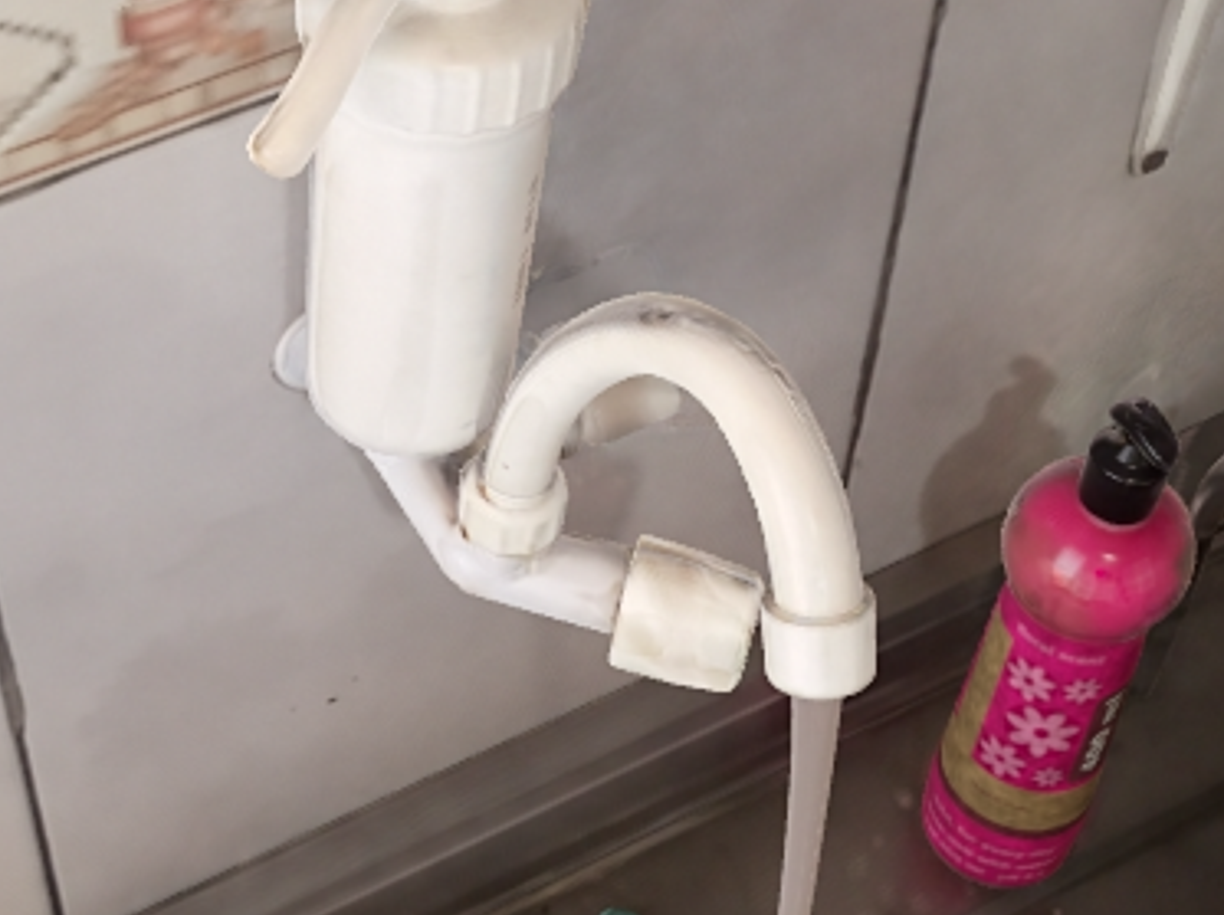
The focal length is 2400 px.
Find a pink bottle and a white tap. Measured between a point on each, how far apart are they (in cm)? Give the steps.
Pink bottle: at (1025, 828), depth ≈ 95.8 cm
White tap: at (434, 172), depth ≈ 60.7 cm
Difference across the image ≈ 34.0 cm
Depth difference = 95.8 − 60.7 = 35.1 cm
Straight-line distance = √(difference across the image² + depth difference²) = √(34.0² + 35.1²) = 48.9 cm
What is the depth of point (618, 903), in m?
0.996
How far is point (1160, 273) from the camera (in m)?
0.991
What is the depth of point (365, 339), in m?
0.660
